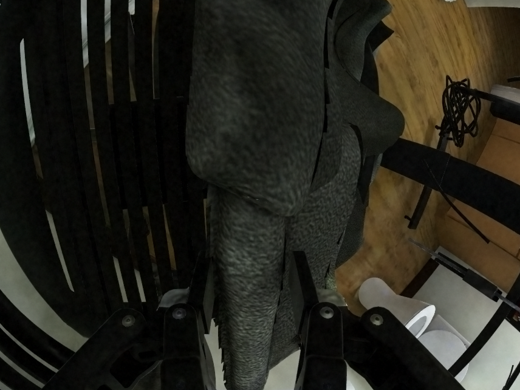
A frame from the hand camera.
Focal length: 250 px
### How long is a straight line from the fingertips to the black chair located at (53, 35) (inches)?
Approximately 11.2in

